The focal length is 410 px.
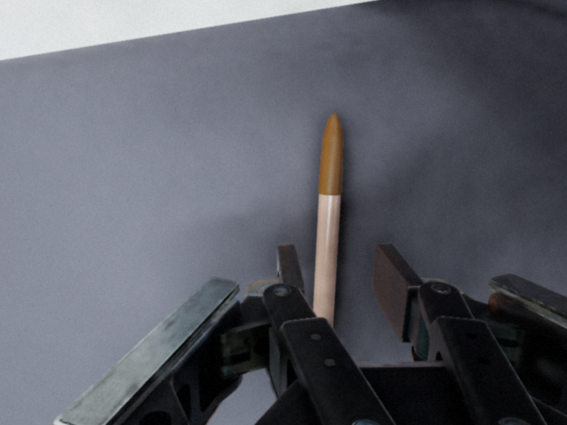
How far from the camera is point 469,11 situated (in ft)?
0.586

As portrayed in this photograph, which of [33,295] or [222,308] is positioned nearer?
[222,308]

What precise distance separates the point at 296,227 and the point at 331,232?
0.057 feet

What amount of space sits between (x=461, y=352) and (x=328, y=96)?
0.398 feet

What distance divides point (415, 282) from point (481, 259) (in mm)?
79

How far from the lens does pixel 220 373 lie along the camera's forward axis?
11.6 cm

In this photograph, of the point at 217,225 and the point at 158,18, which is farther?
the point at 158,18

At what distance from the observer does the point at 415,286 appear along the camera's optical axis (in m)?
0.133

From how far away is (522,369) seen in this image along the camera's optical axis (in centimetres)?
12.2

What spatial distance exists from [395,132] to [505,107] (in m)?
0.048

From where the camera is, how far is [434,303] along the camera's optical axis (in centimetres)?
11.7

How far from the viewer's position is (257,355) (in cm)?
11.9

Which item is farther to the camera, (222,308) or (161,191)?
(161,191)

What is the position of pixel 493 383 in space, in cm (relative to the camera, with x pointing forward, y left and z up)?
(8.1, -4.0, -3.3)

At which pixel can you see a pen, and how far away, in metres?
(332, 222), 0.180 metres

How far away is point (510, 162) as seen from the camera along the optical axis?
189 mm

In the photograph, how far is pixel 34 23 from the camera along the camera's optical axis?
60.6 centimetres

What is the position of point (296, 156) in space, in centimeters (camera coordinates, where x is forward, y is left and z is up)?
(18.3, -0.5, 2.5)
